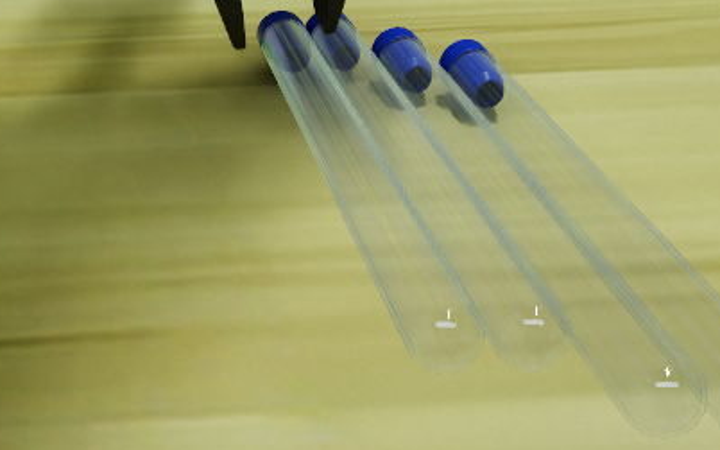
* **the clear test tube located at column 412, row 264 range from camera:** 177 millimeters
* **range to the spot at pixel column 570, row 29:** 308 millimeters
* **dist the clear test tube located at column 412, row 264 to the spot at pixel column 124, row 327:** 63 millimeters
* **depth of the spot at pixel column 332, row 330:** 187 millimeters
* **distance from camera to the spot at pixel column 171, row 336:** 189 millimeters
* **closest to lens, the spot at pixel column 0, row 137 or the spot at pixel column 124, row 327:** the spot at pixel column 124, row 327
